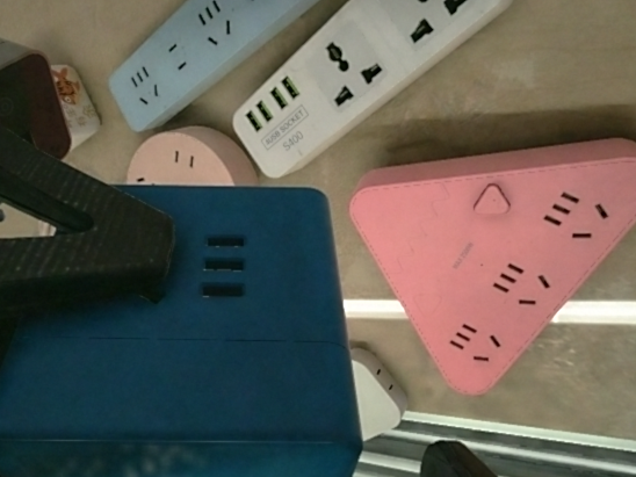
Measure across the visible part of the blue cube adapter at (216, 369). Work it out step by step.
Real span ≈ 5.7 cm
Endpoints: (1, 365), (353, 372)
Apparent span = sqrt((353 - 1)^2 + (372 - 365)^2) = 352 px
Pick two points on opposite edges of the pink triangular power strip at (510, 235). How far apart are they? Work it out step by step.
Real span ≈ 9.5 cm
Endpoints: (426, 162), (575, 292)
Apparent span = sqrt((575 - 426)^2 + (292 - 162)^2) = 198 px
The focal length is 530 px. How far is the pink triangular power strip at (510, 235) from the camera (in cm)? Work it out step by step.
Depth = focal length * real span / apparent span = 530 * 9.5 / 198 = 25.4 cm
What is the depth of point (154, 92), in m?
0.353
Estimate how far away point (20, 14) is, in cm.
43.8
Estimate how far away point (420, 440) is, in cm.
38.0
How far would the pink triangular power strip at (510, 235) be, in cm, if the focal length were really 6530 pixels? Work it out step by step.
Depth = focal length * real span / apparent span = 6530 * 9.5 / 198 = 313.3 cm
